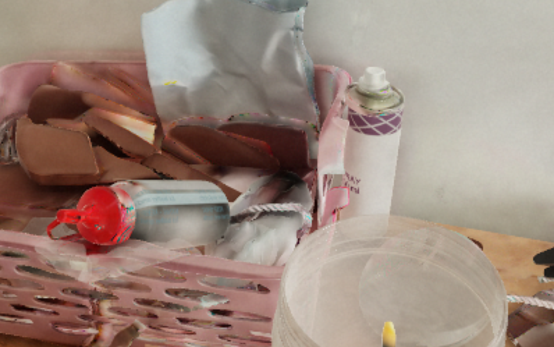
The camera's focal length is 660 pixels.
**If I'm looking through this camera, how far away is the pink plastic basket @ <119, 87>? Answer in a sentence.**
From the viewpoint of this photo, the pink plastic basket @ <119, 87> is 650 mm away.

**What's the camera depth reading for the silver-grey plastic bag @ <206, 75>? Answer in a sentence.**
From the lens, the silver-grey plastic bag @ <206, 75> is about 607 mm away.

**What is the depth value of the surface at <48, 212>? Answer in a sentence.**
The distance from the camera to the surface at <48, 212> comes out to 559 mm.

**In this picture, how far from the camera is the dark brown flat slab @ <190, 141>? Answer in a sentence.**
The camera depth at the dark brown flat slab @ <190, 141> is 638 mm.

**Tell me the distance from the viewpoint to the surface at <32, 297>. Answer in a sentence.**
The distance from the camera to the surface at <32, 297> comes out to 504 mm.

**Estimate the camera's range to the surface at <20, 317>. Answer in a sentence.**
The depth of the surface at <20, 317> is 540 mm.

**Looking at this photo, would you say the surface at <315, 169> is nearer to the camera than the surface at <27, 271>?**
Nope.

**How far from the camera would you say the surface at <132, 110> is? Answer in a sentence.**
From the viewpoint of this photo, the surface at <132, 110> is 647 mm away.

